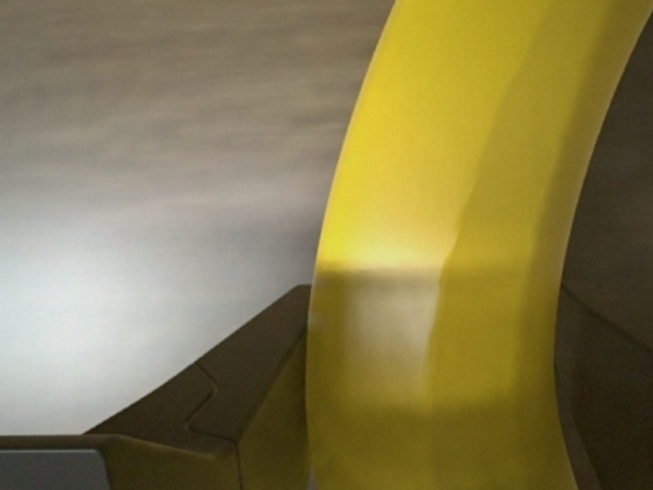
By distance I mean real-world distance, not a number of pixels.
Input: How far are pixel (125, 232) and pixel (452, 318) from each other? Answer in a sentence.
Output: The actual distance between pixel (125, 232) and pixel (452, 318) is close to 8.8 centimetres.
Input: Out of pixel (125, 232) and pixel (452, 318), which one is the farther away? Answer in a sentence.
Output: Measured from the camera, the farther of pixel (125, 232) and pixel (452, 318) is pixel (125, 232).
Input: Give me the range from the camera to pixel (515, 98). Answer in a sentence.
Output: From where the picture was taken, pixel (515, 98) is about 7.9 centimetres away.
Input: If I'm looking through this camera, how far away is pixel (19, 97)? Answer in a sentence.
Output: Measured from the camera, pixel (19, 97) is 14.6 centimetres away.
Input: What's the distance to pixel (11, 402) from the camera position? Answer in a sentence.
Output: Pixel (11, 402) appears at a camera distance of 14.8 centimetres.
Input: pixel (30, 33) vs pixel (634, 312), which is further away
Answer in a sentence.
Output: Of pixel (30, 33) and pixel (634, 312), the more distant from the viewpoint is pixel (30, 33).
Input: For the log: distance between pixel (515, 98) and pixel (30, 33)? Answer in a sentence.
Output: The segment joining pixel (515, 98) and pixel (30, 33) has a length of 11.2 centimetres.
